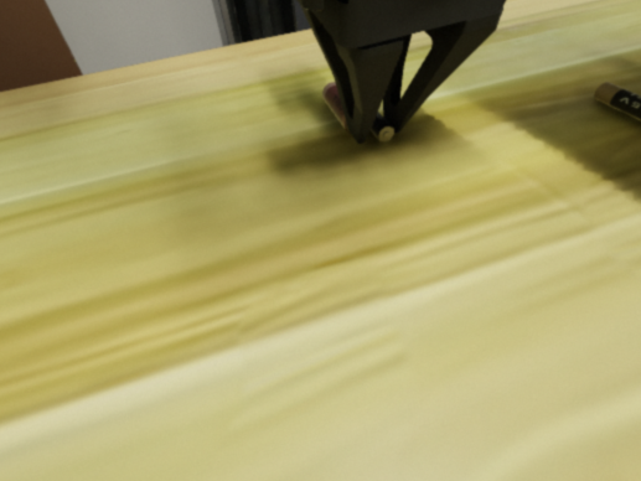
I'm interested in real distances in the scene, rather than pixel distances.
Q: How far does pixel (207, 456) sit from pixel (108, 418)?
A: around 1.4 inches
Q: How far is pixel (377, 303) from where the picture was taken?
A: around 5.5 inches
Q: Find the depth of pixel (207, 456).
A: around 4.2 inches
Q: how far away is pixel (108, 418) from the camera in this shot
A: around 4.6 inches
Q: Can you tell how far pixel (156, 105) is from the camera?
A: around 11.3 inches
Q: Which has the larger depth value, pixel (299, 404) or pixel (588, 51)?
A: pixel (588, 51)
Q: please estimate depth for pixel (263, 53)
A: around 13.8 inches
